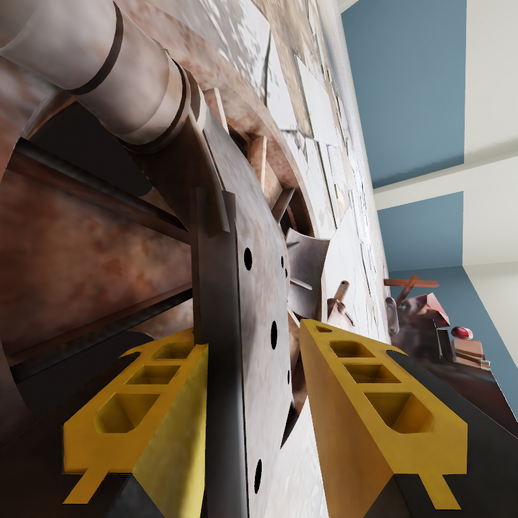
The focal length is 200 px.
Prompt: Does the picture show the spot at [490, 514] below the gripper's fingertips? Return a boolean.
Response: True.

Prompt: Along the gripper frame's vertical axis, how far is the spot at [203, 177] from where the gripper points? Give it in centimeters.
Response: The up/down move of the end effector in its own frame that lines it up with the spot at [203, 177] is 6.5 centimetres up.

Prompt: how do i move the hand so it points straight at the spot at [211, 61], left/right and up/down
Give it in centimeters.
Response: Aiming the tool tip at the spot at [211, 61] without moving forward requires 3.4 centimetres left and 12.7 centimetres up.

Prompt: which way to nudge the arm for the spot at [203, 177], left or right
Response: The lateral correction needed for the spot at [203, 177] is to the left.

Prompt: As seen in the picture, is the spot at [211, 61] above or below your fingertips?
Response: The spot at [211, 61] appears above the fingertips in the picture.

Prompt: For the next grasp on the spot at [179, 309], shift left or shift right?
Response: In this image, the spot at [179, 309] sits on the gripper's left.

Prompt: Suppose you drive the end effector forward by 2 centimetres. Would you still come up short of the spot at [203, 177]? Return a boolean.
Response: false

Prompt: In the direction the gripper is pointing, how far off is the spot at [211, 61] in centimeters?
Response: Along where the gripper points, the separation between its tips and the spot at [211, 61] is 11.1 centimetres.

